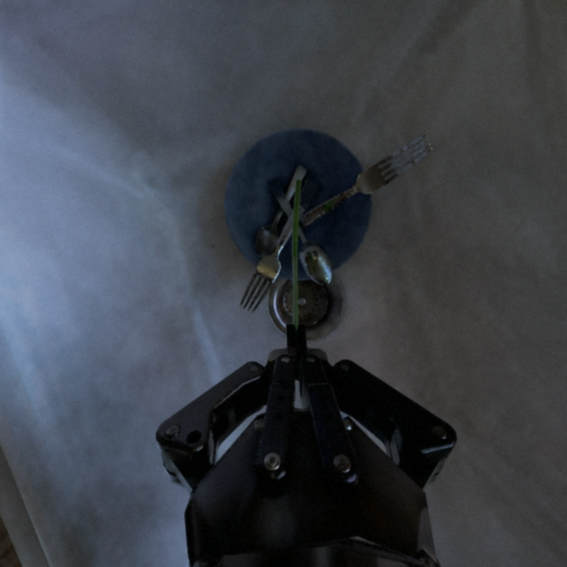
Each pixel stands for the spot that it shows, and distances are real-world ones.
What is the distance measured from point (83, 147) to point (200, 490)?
1.000 feet

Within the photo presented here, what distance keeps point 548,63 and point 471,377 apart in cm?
29.8

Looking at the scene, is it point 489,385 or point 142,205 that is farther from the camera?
point 142,205

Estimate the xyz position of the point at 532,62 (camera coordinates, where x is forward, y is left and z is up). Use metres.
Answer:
(0.155, -0.164, 0.146)

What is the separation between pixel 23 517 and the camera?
0.170 meters

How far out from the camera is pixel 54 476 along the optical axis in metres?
0.152

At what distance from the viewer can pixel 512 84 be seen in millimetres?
168

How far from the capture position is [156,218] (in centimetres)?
32.3

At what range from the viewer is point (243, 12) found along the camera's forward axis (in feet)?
0.578

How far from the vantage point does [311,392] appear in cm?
11.1

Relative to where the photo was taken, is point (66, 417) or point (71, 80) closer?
point (66, 417)

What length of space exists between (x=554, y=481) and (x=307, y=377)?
30.0 centimetres

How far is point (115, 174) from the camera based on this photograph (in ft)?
0.899

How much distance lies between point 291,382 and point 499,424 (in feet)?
0.995

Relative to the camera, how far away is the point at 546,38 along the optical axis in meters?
0.147

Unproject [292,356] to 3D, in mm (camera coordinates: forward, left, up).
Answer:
(140, -5, -44)

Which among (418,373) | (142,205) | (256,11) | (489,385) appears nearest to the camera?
(256,11)
